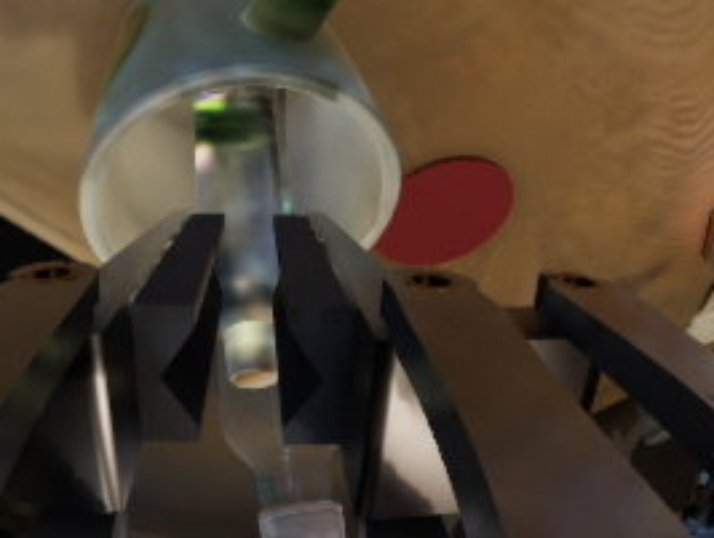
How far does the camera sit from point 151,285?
0.064m

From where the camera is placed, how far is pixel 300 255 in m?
0.084

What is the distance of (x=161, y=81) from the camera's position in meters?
0.104

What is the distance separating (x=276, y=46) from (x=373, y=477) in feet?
0.318

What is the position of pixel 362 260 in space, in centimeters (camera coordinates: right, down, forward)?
(0.1, -0.1, 8.0)

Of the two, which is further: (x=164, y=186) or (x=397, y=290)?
(x=164, y=186)

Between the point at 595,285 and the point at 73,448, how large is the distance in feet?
0.195

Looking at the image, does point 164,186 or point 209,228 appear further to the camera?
point 164,186

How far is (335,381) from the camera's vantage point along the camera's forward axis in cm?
6.4

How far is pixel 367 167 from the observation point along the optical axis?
6.05 inches

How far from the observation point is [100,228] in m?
0.129

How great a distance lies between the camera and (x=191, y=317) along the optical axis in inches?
2.30

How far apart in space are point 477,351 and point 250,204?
10.0cm

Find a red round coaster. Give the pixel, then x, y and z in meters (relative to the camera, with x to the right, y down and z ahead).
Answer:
(434,218), at (0.046, -0.029, 0.306)

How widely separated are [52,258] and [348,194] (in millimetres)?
412

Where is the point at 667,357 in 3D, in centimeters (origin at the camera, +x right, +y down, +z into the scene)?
(2.5, 0.7, 3.7)

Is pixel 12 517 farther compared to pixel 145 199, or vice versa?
pixel 12 517

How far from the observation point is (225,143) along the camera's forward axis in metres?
0.143
